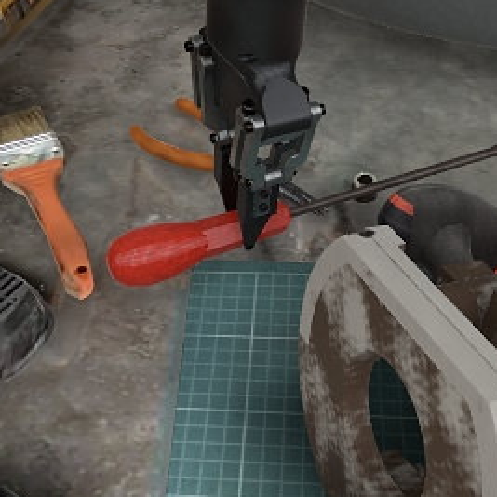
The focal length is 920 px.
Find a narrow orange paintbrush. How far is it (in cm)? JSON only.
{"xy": [32, 151], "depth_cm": 67.0}
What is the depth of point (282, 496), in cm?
48.4
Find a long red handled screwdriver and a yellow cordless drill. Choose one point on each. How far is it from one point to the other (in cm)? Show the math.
Long red handled screwdriver: pixel (147, 265), depth ≈ 52.4 cm
Yellow cordless drill: pixel (8, 10), depth ≈ 75.6 cm
Difference across the image ≈ 24.6 cm
Depth difference = 75.6 − 52.4 = 23.2 cm
Straight-line distance = √(difference across the image² + depth difference²) = √(24.6² + 23.2²) = 33.8 cm
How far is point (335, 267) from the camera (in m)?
0.426
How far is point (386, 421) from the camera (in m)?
0.512
